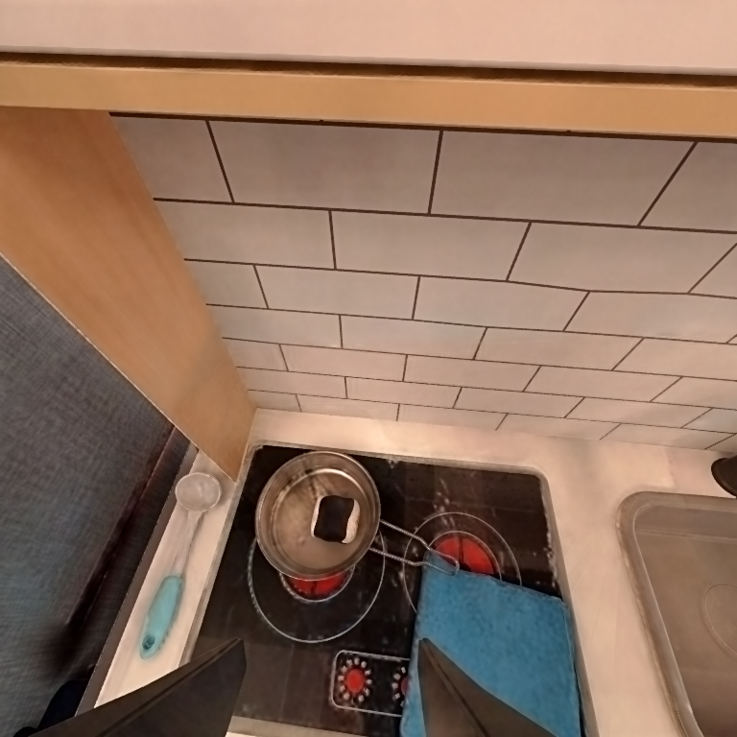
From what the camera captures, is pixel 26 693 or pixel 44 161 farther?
pixel 26 693

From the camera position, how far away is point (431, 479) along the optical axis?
1.028ft

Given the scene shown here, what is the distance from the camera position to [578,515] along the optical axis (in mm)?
299

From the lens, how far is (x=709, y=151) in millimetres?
137

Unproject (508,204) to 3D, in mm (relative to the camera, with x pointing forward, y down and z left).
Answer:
(163, -77, -66)

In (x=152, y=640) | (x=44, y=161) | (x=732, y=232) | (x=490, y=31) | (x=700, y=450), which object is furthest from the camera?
(x=700, y=450)

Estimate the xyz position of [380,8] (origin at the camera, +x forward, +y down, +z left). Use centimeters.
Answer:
(7.0, -7.3, -0.2)

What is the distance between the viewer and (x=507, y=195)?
159mm

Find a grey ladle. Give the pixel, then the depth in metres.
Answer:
(161, 608), 0.254 metres

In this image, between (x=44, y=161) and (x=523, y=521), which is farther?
(x=523, y=521)

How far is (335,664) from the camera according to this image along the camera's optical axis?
0.24 meters

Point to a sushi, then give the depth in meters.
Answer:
(334, 519), 0.264 meters

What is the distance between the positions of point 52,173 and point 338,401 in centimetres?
24.6

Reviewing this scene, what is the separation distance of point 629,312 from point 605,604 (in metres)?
0.22

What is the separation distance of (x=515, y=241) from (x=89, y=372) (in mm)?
345

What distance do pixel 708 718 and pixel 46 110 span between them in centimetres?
55.1

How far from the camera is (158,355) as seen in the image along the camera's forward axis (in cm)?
19.4

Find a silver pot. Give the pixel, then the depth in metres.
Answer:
(298, 561), 0.273 metres

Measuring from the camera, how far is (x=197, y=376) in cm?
23.6

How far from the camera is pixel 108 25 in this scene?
7.7 cm
